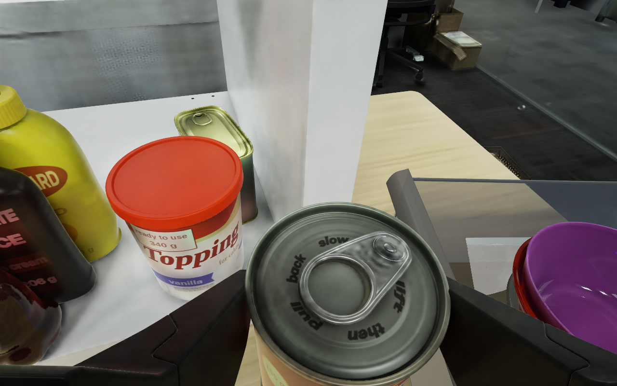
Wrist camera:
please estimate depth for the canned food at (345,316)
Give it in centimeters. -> 8.7
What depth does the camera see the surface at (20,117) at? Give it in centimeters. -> 24.0
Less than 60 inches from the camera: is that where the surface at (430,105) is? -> yep
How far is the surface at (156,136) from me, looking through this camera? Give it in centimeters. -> 47.6
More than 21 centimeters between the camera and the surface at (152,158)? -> yep
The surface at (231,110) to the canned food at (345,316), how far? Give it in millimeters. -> 492
